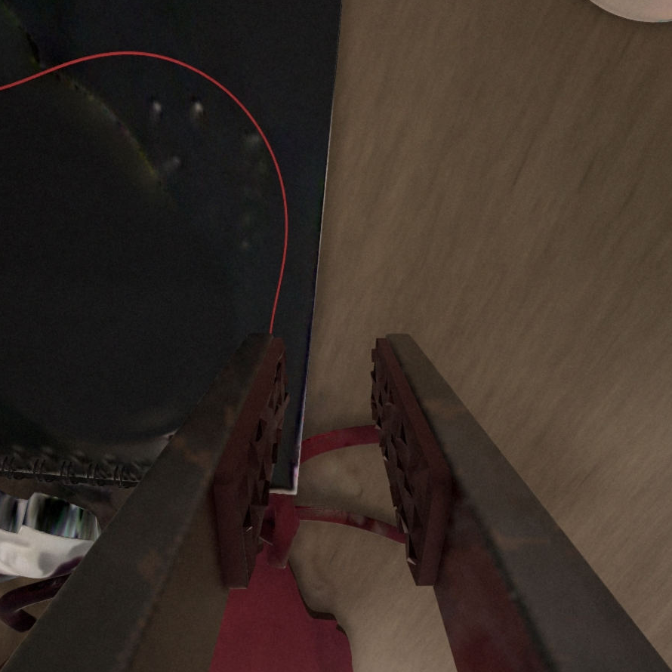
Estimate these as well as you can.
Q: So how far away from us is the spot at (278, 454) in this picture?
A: 14.6 centimeters
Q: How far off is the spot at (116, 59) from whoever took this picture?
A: 10.3 centimeters
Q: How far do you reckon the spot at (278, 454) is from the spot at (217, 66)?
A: 14.4 centimeters
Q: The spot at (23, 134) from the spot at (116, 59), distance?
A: 4.0 centimeters
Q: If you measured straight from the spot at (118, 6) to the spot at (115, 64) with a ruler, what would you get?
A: 1.5 centimeters
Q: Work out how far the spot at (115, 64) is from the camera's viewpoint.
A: 10.4 centimeters
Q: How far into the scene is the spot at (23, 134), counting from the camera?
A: 10.9 centimeters
